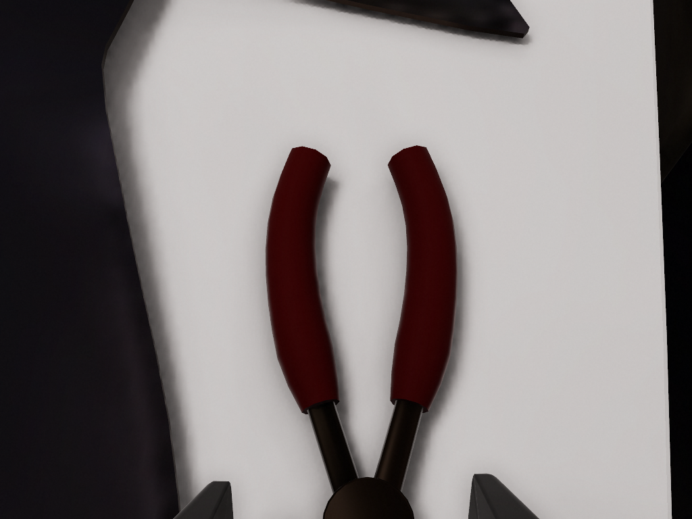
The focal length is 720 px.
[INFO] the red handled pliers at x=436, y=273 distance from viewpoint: 5.2 inches
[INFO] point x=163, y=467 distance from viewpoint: 4.7 inches
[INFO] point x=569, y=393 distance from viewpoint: 5.2 inches
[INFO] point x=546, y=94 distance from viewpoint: 6.4 inches
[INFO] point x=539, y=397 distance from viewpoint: 5.2 inches
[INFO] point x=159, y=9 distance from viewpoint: 6.8 inches
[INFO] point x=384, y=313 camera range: 5.5 inches
